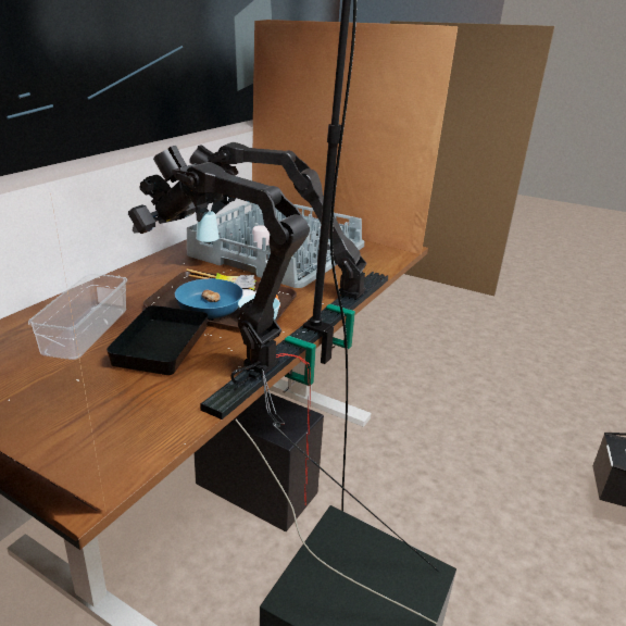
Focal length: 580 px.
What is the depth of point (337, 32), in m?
2.042
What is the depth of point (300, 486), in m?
1.929
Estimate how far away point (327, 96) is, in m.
2.153
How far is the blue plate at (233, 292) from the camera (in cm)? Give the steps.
Actual size ≈ 19.5 cm
Edge pixels: (176, 298), (242, 298)
Size in pixels = 242 - 176 = 66 px
Distance = focal length · actual size / size in pixels = 580 · 19.5 / 66 = 171.4 cm
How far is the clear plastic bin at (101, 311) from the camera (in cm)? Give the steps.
Actual size ≈ 31.7 cm
Edge pixels: (39, 350), (127, 280)
Size in pixels = √((127 - 39)² + (350 - 280)²) = 112 px
Distance = focal length · actual size / size in pixels = 580 · 31.7 / 112 = 164.2 cm
